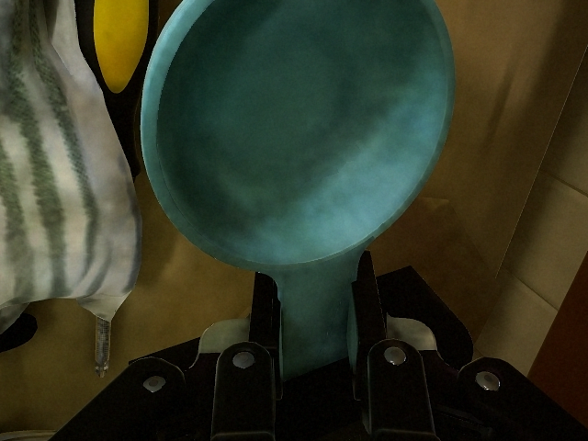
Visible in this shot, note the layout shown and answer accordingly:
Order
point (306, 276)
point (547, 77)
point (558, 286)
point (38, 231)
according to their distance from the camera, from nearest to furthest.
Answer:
point (306, 276) → point (38, 231) → point (547, 77) → point (558, 286)

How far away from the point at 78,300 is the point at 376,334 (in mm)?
127

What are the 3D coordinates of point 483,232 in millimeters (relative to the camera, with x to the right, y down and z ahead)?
(115, 8, 319)

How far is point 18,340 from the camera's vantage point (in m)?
0.212

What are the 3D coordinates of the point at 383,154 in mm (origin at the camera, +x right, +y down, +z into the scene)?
(24, -18, 141)

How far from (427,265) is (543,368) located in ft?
0.480

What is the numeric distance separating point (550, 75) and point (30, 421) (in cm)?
31.3

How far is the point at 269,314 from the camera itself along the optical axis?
0.128 m

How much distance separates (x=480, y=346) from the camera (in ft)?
1.469

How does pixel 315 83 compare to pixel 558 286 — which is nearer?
pixel 315 83

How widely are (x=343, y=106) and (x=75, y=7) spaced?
0.272 feet

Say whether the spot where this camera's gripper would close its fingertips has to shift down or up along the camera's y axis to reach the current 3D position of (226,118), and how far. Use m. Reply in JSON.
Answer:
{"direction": "up", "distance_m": 0.042}

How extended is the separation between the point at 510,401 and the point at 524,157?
22.7 centimetres

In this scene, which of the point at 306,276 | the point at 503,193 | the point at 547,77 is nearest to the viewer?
the point at 306,276

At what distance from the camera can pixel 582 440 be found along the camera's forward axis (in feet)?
0.313

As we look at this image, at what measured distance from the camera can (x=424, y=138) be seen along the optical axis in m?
0.131

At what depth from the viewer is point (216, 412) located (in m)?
0.101

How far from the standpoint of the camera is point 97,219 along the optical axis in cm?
17.5

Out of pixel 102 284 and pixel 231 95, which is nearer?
pixel 231 95

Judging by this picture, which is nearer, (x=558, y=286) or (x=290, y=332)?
(x=290, y=332)

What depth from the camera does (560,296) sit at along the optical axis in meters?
0.371

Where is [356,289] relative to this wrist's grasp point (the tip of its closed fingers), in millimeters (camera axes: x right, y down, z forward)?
(10, 1, -22)

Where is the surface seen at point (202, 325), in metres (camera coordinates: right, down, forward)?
(-0.046, 0.053, 0.266)

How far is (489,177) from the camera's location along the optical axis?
296 millimetres

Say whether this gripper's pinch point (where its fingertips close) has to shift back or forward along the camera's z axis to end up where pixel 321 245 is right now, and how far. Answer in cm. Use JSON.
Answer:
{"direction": "back", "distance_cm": 2.4}

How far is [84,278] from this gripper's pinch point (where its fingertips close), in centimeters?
8.4

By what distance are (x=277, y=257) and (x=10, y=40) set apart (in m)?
0.091
